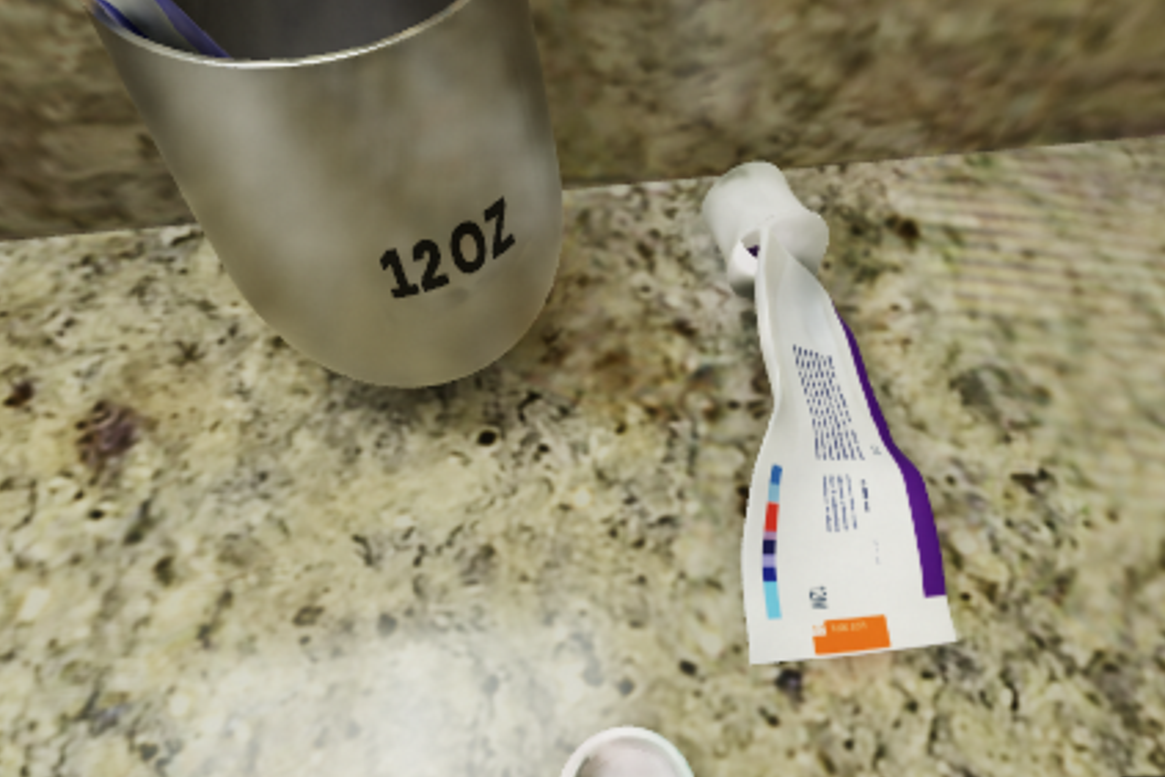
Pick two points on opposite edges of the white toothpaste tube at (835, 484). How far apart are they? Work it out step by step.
Physical size ≈ 12.4 cm
Endpoints: (808, 209), (853, 655)
Size in the image = √((853 − 808)² + (655 − 209)²) = 448 px
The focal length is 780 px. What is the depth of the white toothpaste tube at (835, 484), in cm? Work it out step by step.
Depth = focal length × physical size ÷ size in the image = 780 × 12.4 ÷ 448 = 21.6 cm
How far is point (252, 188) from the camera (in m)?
0.146
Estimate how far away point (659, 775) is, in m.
0.178
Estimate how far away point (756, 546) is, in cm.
20.0
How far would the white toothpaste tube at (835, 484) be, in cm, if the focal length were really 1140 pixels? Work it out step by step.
Depth = focal length × physical size ÷ size in the image = 1140 × 12.4 ÷ 448 = 31.6 cm
